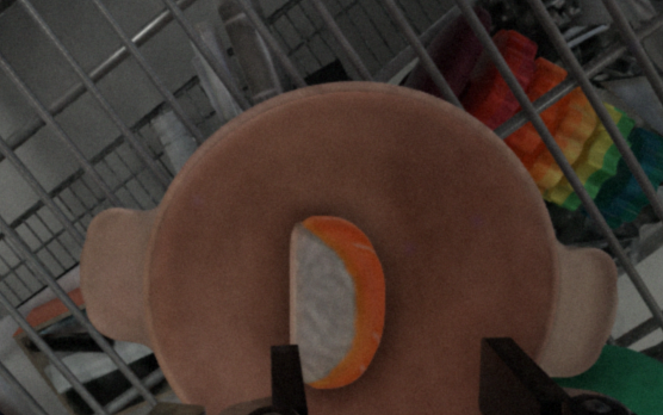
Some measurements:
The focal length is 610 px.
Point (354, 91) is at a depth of 17 centimetres.
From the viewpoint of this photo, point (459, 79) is 58 centimetres away.
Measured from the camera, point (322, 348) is 20 centimetres away.
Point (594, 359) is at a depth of 19 centimetres.
